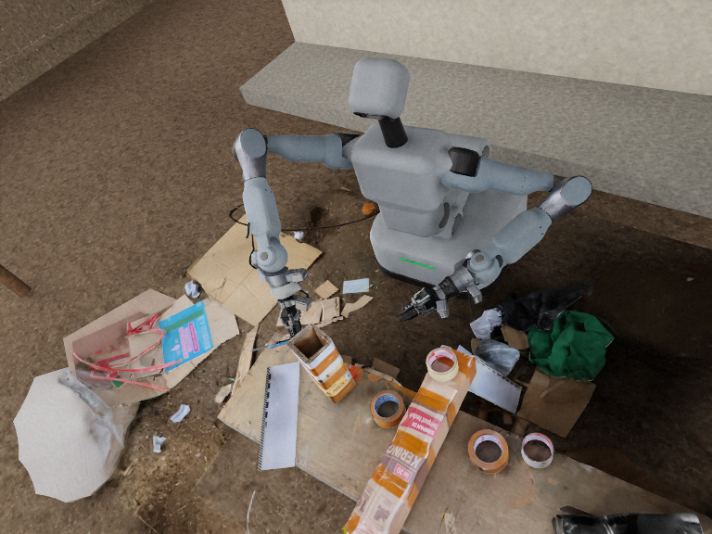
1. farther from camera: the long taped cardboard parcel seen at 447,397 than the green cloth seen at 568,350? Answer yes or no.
No
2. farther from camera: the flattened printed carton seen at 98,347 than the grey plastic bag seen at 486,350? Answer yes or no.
Yes
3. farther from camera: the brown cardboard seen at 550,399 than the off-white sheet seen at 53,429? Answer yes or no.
No
